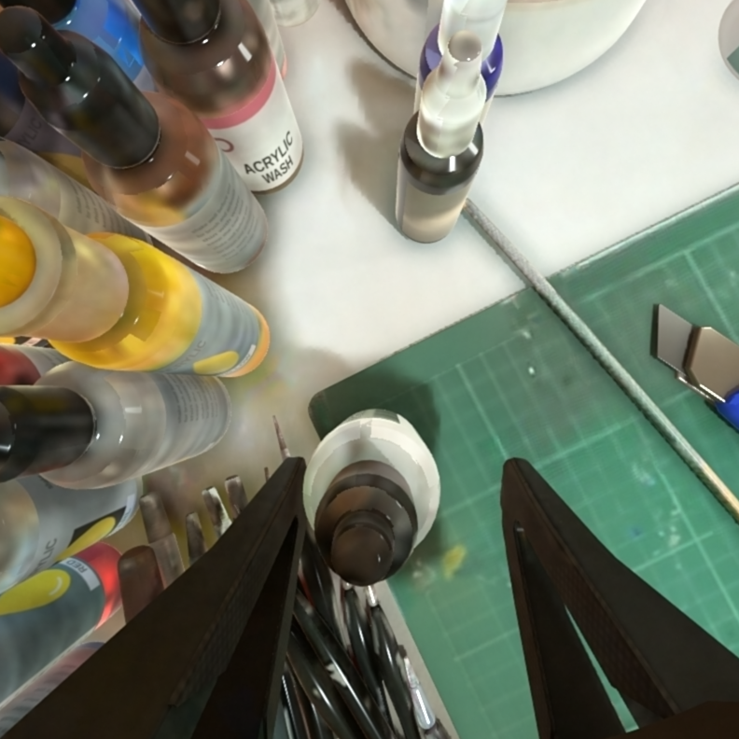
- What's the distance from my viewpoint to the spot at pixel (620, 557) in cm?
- Estimated at 13.9 cm.
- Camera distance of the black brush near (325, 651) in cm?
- Depth: 13.0 cm.
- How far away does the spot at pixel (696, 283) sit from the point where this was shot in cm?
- 14.2 cm from the camera.
